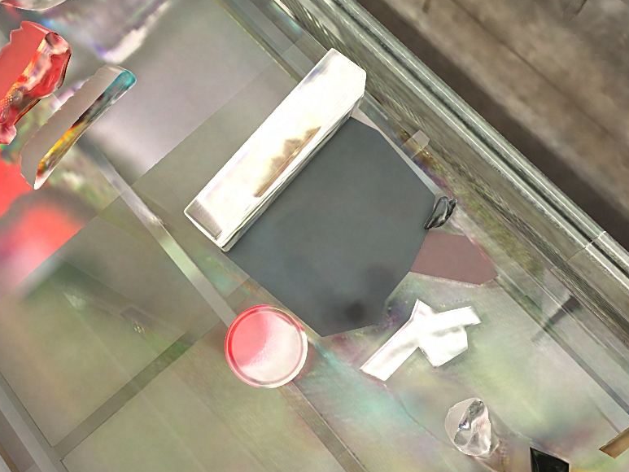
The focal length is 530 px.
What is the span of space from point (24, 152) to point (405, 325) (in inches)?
38.54

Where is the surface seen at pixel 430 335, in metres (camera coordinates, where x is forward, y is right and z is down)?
(1.173, 0.247, 0.218)

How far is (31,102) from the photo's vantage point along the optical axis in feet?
4.11

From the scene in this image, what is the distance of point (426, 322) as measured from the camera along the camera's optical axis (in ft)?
3.87

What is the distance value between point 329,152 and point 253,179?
23.2 cm

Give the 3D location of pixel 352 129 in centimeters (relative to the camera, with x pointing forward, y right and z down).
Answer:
(129.4, 8.6, -24.5)

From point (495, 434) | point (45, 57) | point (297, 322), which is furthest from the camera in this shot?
point (45, 57)

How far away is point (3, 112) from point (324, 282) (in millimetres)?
836

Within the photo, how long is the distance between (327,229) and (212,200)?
27.5cm

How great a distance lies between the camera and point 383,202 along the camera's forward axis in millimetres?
1248

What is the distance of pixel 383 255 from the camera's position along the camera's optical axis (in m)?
1.22

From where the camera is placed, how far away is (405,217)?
1.24 m

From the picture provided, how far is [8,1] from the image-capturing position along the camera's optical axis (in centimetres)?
130.1

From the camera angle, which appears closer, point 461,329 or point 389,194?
point 461,329

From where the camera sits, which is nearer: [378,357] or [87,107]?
[378,357]

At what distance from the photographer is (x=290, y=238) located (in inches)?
48.57

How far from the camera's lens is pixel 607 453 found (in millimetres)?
1076
